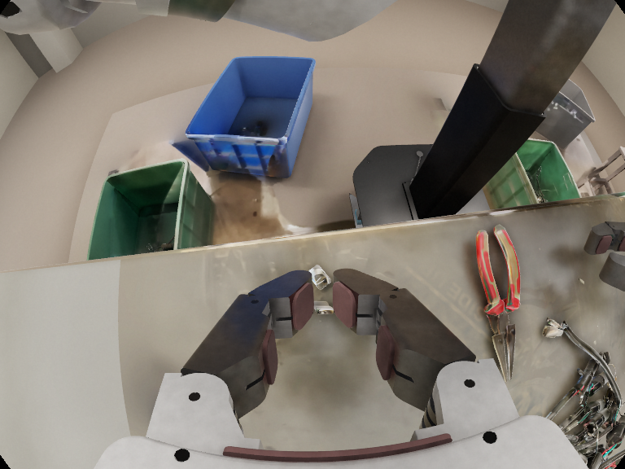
1. Depth estimate for the blue crate seen at (261, 91), please. Answer in cm. A rough figure will do. Leave out the unit.
137
2. 40 cm — is the pliers seen at (514, 283) closer than that to the camera?
yes
3. Assess if point (270, 235) is at a larger distance from the camera than point (581, 259).
yes
4. What's the distance from my viewpoint to point (493, 451)? Answer in cm. A rough figure will do. Leave out the unit.
5
5. Which of point (297, 252) and point (285, 218) is at the front, depth-wise?
point (297, 252)
6. Calculate the distance from the blue crate seen at (261, 91) to the pliers seen at (514, 283). Answer in cm. A rough figure will do. Leave out the unit.
154
7. Point (342, 306) — depth? Answer in cm. A rough figure will do. Leave out the unit.
18
